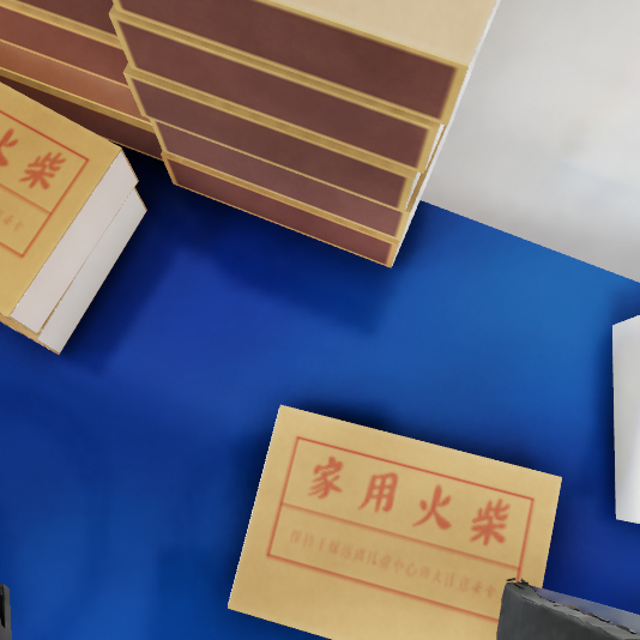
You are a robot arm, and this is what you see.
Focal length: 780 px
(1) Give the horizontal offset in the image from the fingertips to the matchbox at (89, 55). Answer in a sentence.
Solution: The lateral move that lines the hand up with the matchbox at (89, 55) is 0.028 meters left.
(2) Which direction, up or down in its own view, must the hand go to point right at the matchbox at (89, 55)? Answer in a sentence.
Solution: In my own camera frame, to point at the matchbox at (89, 55) I have to go up.
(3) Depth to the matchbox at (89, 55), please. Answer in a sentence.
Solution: The range from the camera to the matchbox at (89, 55) is 0.135 meters.
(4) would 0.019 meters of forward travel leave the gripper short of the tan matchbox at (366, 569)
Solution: Yes
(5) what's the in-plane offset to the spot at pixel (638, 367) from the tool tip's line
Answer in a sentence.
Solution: To center the spot at pixel (638, 367) on the tool axis, the gripper moves 0.070 meters right and 0.018 meters up.
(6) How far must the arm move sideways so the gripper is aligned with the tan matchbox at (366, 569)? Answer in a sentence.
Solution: Lining my fingers up with the tan matchbox at (366, 569) takes a sideways move of 0.020 meters right.
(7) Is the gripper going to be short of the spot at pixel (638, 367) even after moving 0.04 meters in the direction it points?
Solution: Yes
